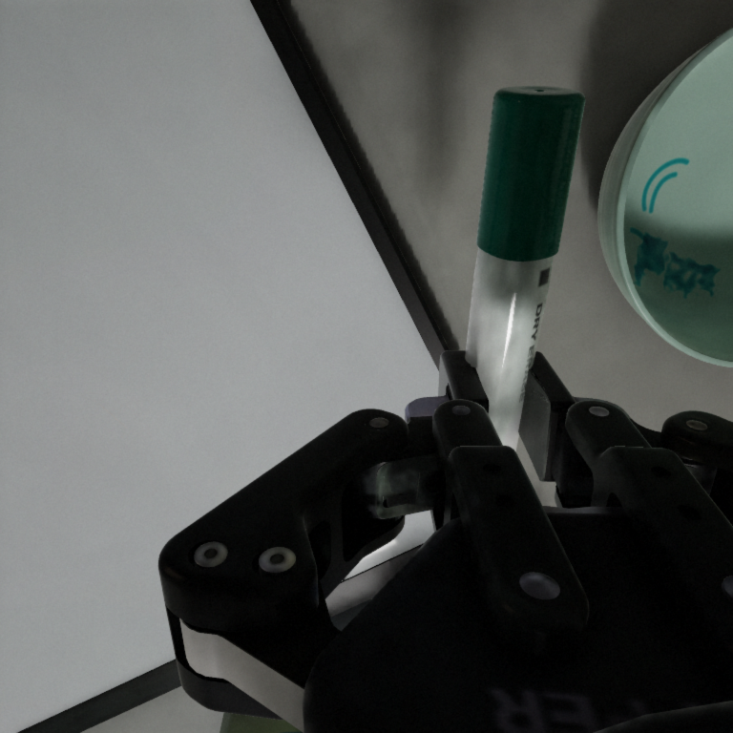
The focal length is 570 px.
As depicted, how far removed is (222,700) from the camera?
0.087 m

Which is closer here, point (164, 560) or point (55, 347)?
point (164, 560)

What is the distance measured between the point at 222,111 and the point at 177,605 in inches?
9.78

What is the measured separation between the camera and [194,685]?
88 millimetres

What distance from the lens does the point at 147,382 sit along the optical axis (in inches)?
12.34

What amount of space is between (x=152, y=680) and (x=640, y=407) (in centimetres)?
35.9

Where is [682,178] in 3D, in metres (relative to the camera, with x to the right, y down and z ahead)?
(0.167, -0.099, 0.302)

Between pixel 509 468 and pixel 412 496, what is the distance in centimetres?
3.2

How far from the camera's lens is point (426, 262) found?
0.316 m

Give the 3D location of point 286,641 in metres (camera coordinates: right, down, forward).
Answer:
(-0.011, 0.038, 0.080)

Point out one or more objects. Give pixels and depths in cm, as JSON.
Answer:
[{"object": "white marker", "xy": [520, 311], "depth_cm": 14.0}]

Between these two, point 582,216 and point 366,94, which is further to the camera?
point 582,216

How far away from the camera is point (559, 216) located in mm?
131

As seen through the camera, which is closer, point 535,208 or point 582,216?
point 535,208

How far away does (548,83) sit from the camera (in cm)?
29.0

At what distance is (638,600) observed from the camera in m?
0.078

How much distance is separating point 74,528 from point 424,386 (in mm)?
223

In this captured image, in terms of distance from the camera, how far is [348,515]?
12.8cm
